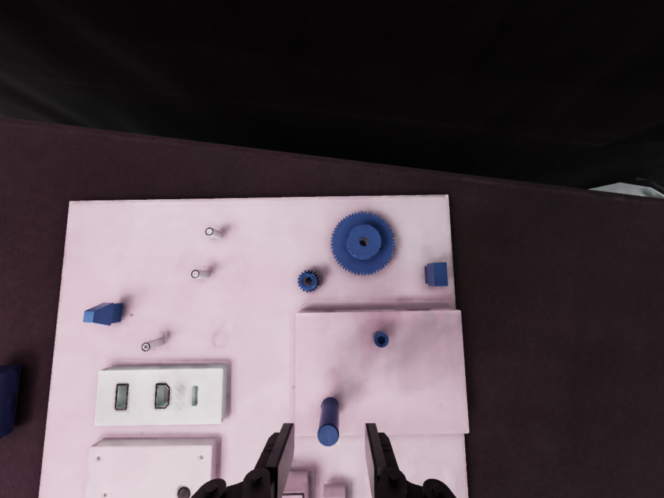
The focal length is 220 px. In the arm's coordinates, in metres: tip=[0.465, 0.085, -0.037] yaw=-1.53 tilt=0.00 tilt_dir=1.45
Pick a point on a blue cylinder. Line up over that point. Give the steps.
Blue cylinder: at (329, 427)
Where the gripper would land: (330, 428)
Error right in the image: about 0.000 m
Error up in the image: about 0.002 m
Image right, in the arm's axes = (cos(yaw), sin(yaw)) = (cos(-1.53), sin(-1.53)) = (0.041, -0.999)
Image up, in the arm's axes = (-sin(yaw), cos(yaw)) = (0.999, 0.041)
Move = error right * image right + error up * image up = 0.000 * (0.041, -0.999) + 0.002 * (0.999, 0.041) = (0.002, 0.000) m
Goal = tip + move = (0.465, 0.085) + (0.002, 0.000) = (0.467, 0.085) m
Distance to move = sqrt(0.002^2 + 0.000^2) = 0.002 m
Lined up already (within 0.02 m)? 0.002 < 0.02, so yes
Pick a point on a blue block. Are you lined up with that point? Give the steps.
Blue block: at (104, 318)
Where the gripper would land: (330, 428)
Error right in the image: about -0.201 m
Error up in the image: about 0.072 m
Image right, in the arm's axes = (cos(yaw), sin(yaw)) = (cos(-1.53), sin(-1.53)) = (0.041, -0.999)
Image up, in the arm's axes = (-sin(yaw), cos(yaw)) = (0.999, 0.041)
Move = error right * image right + error up * image up = -0.201 * (0.041, -0.999) + 0.072 * (0.999, 0.041) = (0.064, 0.204) m
Goal = tip + move = (0.465, 0.085) + (0.064, 0.204) = (0.529, 0.289) m
Distance to move = sqrt(0.064^2 + 0.204^2) = 0.214 m
Lined up (within 0.02 m)? 0.214 >= 0.02, so no
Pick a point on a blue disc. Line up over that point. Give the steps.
Blue disc: at (376, 240)
Where the gripper would land: (330, 428)
Error right in the image: about 0.041 m
Error up in the image: about 0.140 m
Image right, in the arm's axes = (cos(yaw), sin(yaw)) = (cos(-1.53), sin(-1.53)) = (0.041, -0.999)
Image up, in the arm's axes = (-sin(yaw), cos(yaw)) = (0.999, 0.041)
Move = error right * image right + error up * image up = 0.041 * (0.041, -0.999) + 0.140 * (0.999, 0.041) = (0.142, -0.035) m
Goal = tip + move = (0.465, 0.085) + (0.142, -0.035) = (0.607, 0.050) m
Distance to move = sqrt(0.142^2 + (-0.035)^2) = 0.146 m
Lined up already (within 0.02 m)? 0.146 >= 0.02, so no
